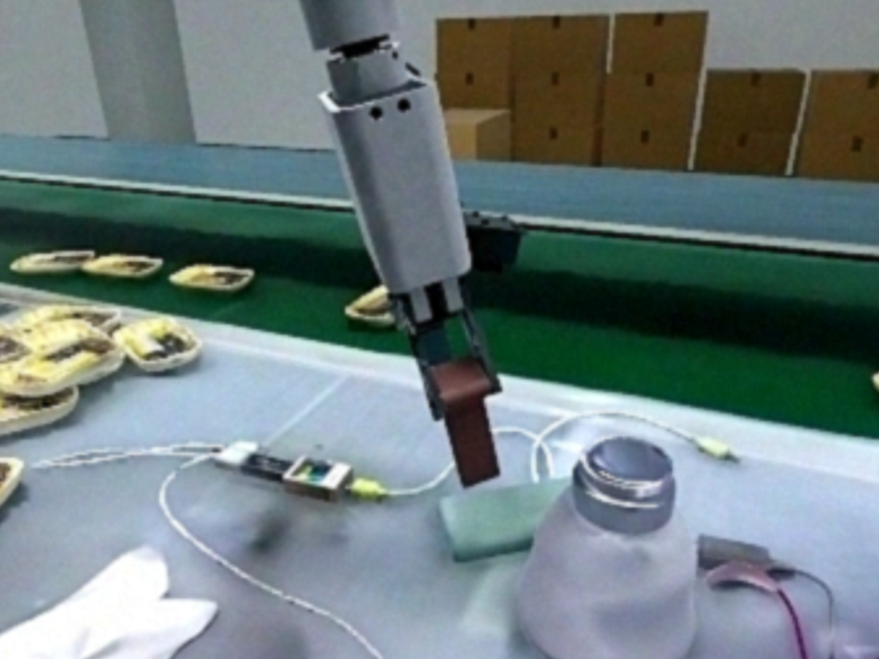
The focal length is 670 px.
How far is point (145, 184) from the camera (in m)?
1.36
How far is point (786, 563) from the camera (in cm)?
36.5
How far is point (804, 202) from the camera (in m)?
1.10
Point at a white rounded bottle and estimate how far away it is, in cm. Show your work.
Location: (613, 558)
Edges: (525, 562), (695, 562)
Apparent size = 695 − 525 = 170 px
Actual size ≈ 8.0 cm
Depth = focal length × actual size / apparent size = 670 × 8.0 / 170 = 31.5 cm
